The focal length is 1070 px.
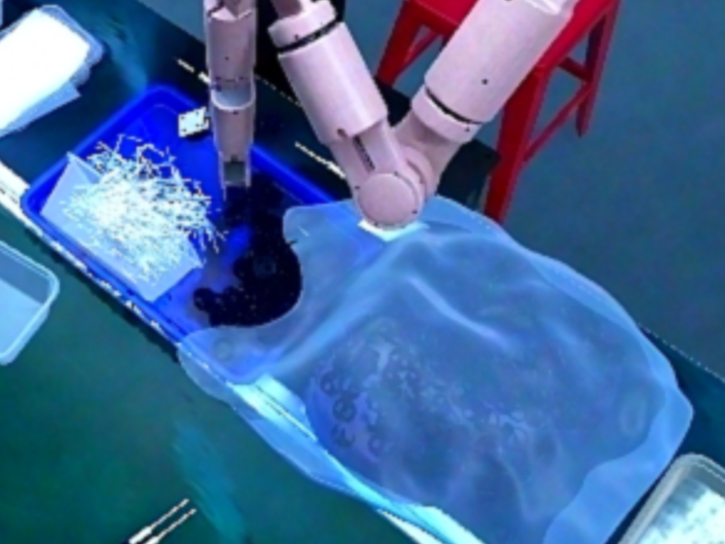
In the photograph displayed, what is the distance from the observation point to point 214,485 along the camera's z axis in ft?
3.770

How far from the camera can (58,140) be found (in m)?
1.331

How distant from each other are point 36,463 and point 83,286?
0.220 m

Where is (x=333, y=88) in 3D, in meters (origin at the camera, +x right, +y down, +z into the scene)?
(-0.026, -0.163, 0.956)

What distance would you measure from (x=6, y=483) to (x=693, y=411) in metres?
0.741

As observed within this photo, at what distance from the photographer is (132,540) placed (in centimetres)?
109.3

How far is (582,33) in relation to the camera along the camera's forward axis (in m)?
1.901

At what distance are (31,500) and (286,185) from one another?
1.586ft

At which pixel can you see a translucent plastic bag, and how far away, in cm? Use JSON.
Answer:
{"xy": [497, 339], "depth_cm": 112.1}

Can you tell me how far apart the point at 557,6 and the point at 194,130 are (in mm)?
379

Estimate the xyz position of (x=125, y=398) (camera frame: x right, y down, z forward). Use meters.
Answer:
(-0.265, 0.142, 1.183)

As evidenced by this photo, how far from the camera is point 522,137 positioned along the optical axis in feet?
6.448

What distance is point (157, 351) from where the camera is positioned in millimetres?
1214

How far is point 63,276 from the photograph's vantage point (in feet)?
4.086

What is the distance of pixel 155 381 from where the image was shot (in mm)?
1197
